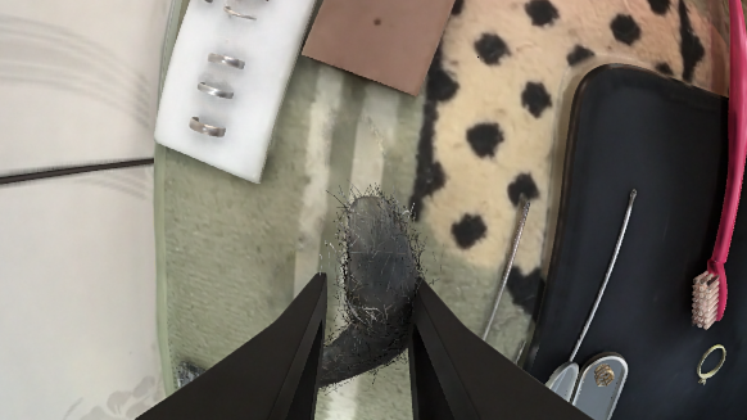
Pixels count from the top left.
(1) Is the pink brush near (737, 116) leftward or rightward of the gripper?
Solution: Right.
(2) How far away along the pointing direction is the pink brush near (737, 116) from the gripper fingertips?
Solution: Around 2.4 cm.
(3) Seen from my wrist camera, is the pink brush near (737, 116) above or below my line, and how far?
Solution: 6.0 cm up.
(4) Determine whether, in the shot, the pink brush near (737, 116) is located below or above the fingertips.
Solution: Above.
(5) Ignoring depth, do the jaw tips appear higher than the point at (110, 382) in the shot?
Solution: Yes.
